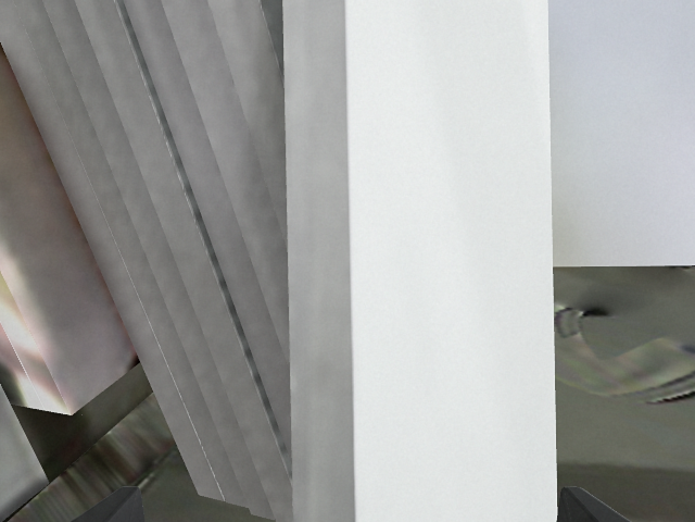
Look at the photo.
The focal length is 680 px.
(1) So is the spot at pixel (x=648, y=479) left of the fingers, or right of them?
Solution: Right!
(2) So is the spot at pixel (x=515, y=185) left of the fingers, or right of them?
Solution: Right!
(3) So is the spot at pixel (x=460, y=346) left of the fingers, or right of them?
Solution: Right!
(4) After a 0.1 m push forward along its pointing axis, is the end effector still shy of the spot at pixel (x=460, y=346)? (Y/N)
Solution: N
(5) how far forward must the claw go to be level with the spot at pixel (x=515, y=185)
[m]
Solution: 0.115 m along the approach axis.
(6) How far should I advance the hand so its fingertips are level with the spot at pixel (x=648, y=479)? [m]
Solution: Around 0.292 m to go.
